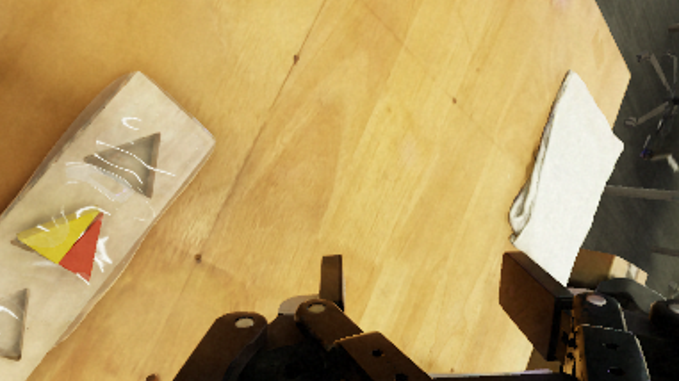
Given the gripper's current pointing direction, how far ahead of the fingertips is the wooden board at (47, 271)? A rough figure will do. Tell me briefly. 4 cm from the fingertips.
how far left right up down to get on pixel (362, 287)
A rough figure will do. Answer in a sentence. Jog 1 cm to the left and 10 cm down.
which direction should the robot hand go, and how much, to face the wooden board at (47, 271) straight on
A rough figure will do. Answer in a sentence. Move 16 cm to the left and 2 cm down.
